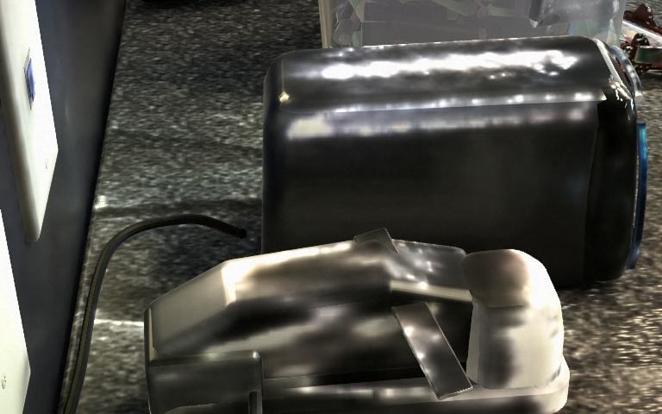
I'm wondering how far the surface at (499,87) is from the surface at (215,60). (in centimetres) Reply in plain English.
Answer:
Close to 28.2 centimetres.
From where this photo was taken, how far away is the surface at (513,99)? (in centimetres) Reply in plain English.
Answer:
56.5 centimetres from the camera.
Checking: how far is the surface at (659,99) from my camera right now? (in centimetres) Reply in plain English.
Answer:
That's 75.9 centimetres.
